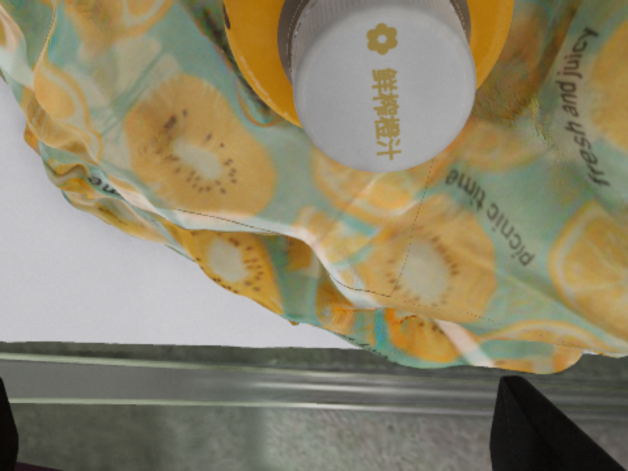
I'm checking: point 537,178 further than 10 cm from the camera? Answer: yep
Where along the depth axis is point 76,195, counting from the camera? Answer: Approximately 30.4 cm.
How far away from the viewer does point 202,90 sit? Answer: The depth is 23.0 cm.
